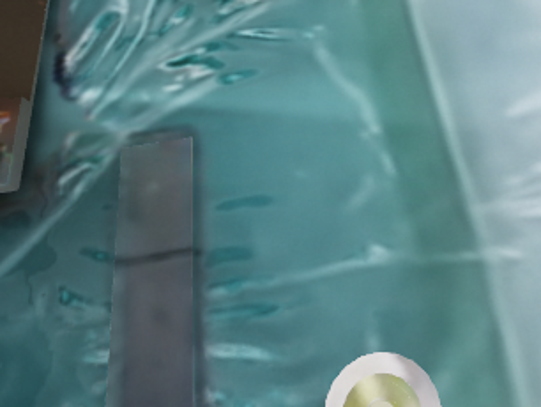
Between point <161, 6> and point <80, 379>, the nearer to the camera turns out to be point <80, 379>.
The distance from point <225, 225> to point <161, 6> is 0.154 m.
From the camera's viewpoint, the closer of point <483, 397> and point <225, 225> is point <483, 397>.
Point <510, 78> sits 0.260 m from the camera.
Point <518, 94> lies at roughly 0.255 m from the camera.
